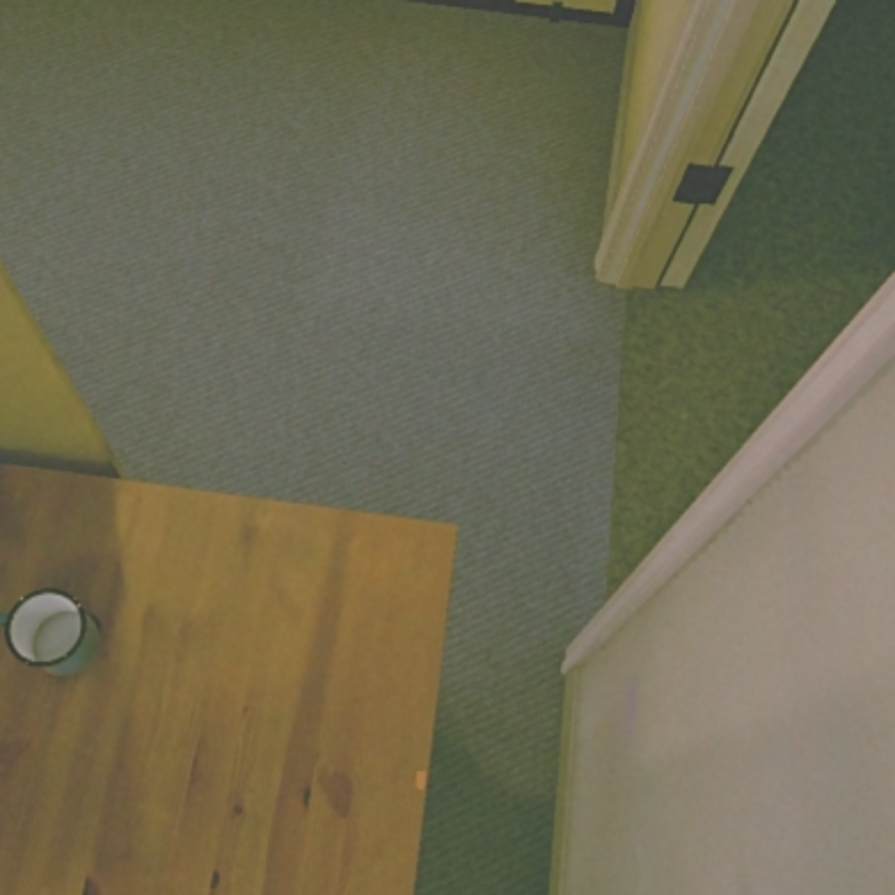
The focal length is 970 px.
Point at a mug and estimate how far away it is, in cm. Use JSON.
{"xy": [53, 639], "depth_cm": 117.1}
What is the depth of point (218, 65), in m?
2.38
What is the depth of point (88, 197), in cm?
225.5
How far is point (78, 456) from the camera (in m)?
1.28
